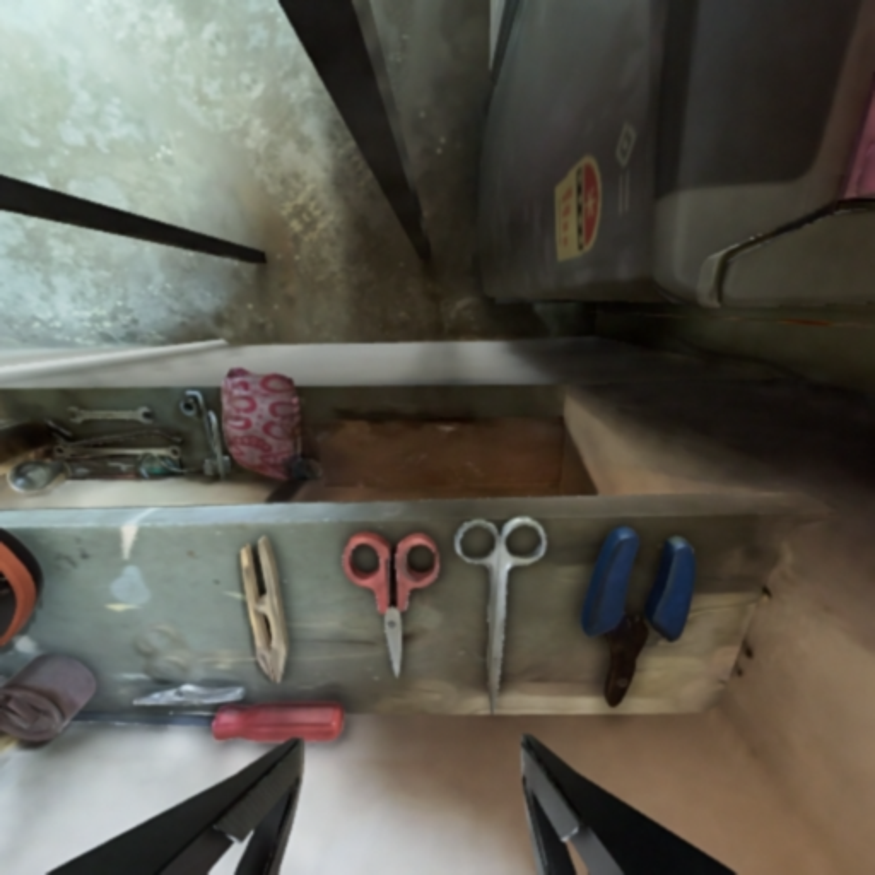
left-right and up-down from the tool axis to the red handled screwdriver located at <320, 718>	Left: 8.0 cm / down: 9.2 cm
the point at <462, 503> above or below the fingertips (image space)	Above
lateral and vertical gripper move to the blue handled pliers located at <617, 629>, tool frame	Right: 13.5 cm / down: 1.5 cm
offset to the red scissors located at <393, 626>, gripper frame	Left: 2.3 cm / down: 1.6 cm / forward: 14.2 cm
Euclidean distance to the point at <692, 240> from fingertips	32.6 cm
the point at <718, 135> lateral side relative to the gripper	Right
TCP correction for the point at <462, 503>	Right: 2.6 cm / up: 7.3 cm
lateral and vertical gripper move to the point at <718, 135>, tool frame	Right: 17.9 cm / up: 30.2 cm
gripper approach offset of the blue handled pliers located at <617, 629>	13.5 cm
